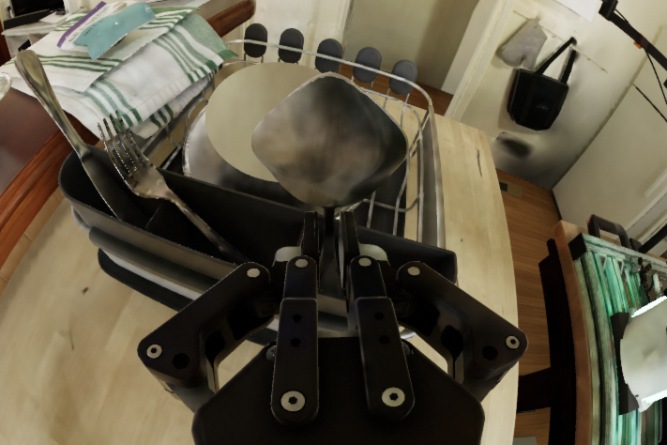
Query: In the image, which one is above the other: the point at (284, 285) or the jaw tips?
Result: The jaw tips appear above the point at (284, 285) in the image.
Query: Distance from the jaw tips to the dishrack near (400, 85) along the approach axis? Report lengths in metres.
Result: Something like 0.320 metres.
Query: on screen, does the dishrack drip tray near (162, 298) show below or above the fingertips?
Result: In the frame, the dishrack drip tray near (162, 298) is below the fingertips.
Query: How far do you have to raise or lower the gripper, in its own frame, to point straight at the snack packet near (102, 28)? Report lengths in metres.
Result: Shift 0.135 metres up.
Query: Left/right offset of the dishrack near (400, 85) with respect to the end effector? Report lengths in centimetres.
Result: About 12.3 centimetres right.
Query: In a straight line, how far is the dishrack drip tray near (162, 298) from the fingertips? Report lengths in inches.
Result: roughly 6.9 inches
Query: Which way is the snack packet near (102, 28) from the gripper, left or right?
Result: Left, judging by the image.
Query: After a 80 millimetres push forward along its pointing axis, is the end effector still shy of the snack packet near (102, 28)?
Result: yes
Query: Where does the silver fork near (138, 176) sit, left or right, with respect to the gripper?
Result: Pretty sure it's left.
